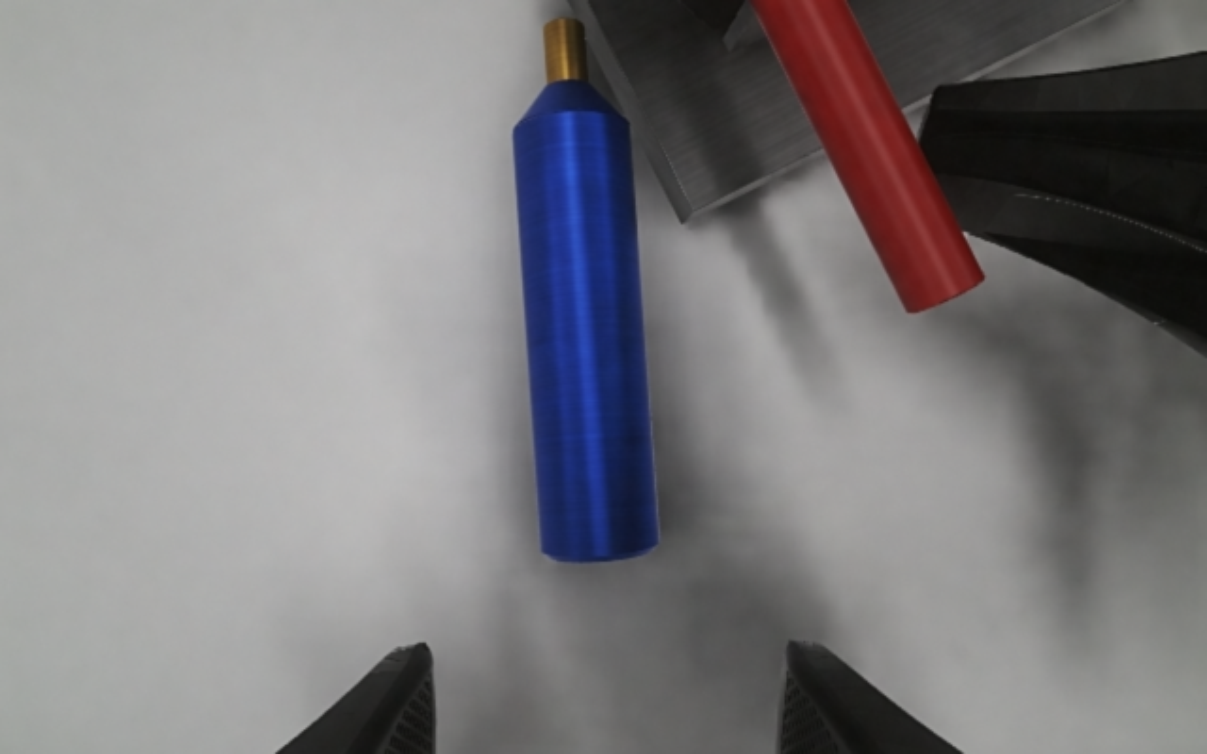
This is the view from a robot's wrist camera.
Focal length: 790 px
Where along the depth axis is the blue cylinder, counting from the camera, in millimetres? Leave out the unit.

173

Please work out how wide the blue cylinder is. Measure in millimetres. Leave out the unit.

27

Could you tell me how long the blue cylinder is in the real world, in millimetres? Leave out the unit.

124

